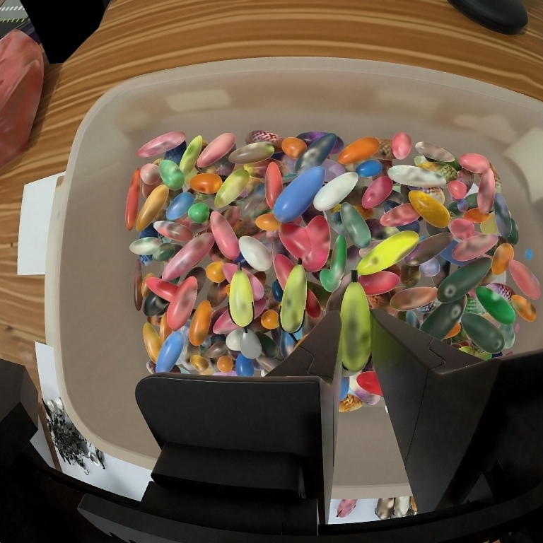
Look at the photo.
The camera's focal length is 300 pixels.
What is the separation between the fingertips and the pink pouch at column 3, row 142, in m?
0.409 m
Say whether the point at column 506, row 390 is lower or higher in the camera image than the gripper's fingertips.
lower
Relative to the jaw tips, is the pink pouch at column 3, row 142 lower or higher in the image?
higher
